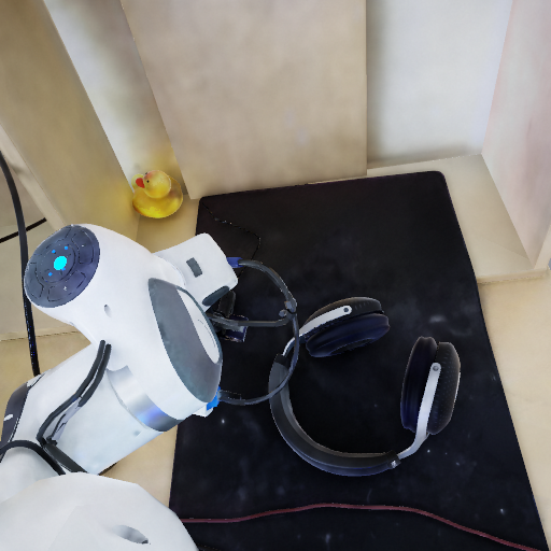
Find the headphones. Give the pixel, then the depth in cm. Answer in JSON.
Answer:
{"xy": [428, 370], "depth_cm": 57.5}

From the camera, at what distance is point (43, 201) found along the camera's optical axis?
1.962 feet

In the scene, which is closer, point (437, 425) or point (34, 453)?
point (34, 453)

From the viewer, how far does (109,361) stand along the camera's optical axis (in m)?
0.403

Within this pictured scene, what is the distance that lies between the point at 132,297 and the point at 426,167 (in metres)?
0.626

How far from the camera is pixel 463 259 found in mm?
751

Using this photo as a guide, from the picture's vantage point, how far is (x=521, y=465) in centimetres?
59.2

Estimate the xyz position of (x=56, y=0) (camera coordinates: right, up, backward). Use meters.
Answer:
(-0.284, 0.356, -0.693)

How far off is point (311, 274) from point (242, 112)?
25.9cm

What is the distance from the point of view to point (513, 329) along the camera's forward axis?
69.8 cm

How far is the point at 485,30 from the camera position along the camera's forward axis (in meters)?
0.761

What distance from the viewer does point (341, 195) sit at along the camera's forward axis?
0.864 meters

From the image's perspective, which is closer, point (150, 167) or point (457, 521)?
point (457, 521)

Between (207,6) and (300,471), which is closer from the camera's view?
(300,471)

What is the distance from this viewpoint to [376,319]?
63.9 cm

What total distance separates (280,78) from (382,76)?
0.169m

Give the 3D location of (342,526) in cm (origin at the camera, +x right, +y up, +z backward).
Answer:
(7.3, -27.2, -57.9)

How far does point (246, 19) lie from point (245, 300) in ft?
1.210

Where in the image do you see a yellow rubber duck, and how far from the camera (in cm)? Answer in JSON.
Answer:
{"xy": [160, 202], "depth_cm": 86.4}
